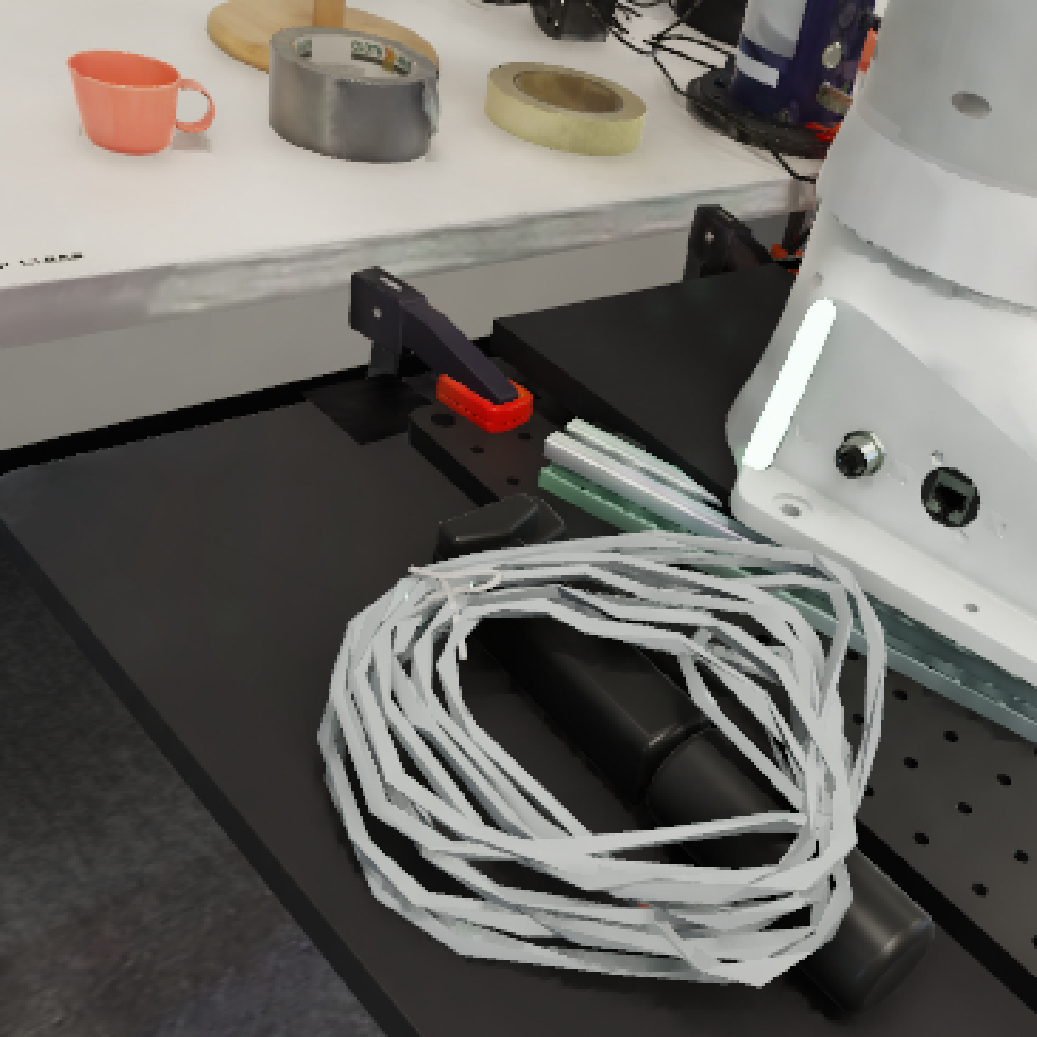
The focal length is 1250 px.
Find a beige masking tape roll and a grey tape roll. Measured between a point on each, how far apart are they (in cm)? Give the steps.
Beige masking tape roll: at (607, 117), depth ≈ 88.4 cm
Grey tape roll: at (321, 83), depth ≈ 75.2 cm
Gap in the image plane ≈ 16.6 cm
Depth gap = 88.4 - 75.2 = 13.2 cm
Distance = sqrt(gap in the image plane^2 + depth gap^2) = sqrt(16.6^2 + 13.2^2) = 21.2 cm
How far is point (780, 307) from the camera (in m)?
0.65
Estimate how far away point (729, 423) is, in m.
0.53
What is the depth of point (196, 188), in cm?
70.1
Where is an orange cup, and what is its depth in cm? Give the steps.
Pixel: (109, 94)
Edges: (76, 103), (215, 103)
Size in pixels = 215 - 76 = 139 px
True size ≈ 7.6 cm
Depth = focal length * true size / size in pixels = 1250 * 7.6 / 139 = 68.3 cm
